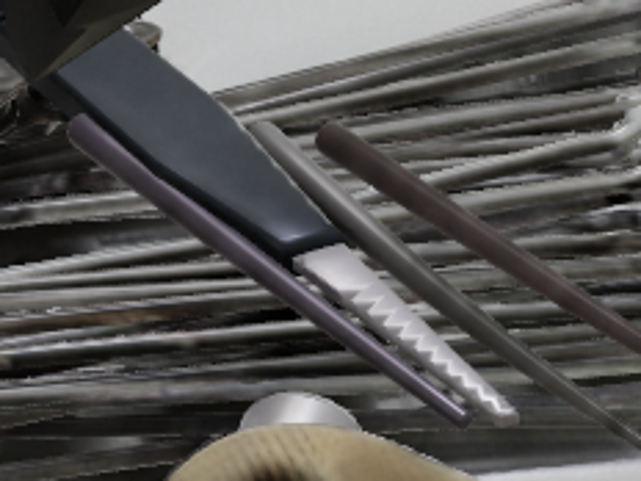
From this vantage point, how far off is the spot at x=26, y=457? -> roughly 68.3 cm
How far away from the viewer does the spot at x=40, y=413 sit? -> roughly 67.4 cm
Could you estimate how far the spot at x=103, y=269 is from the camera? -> roughly 68.3 cm
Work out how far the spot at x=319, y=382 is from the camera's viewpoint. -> roughly 68.0 cm
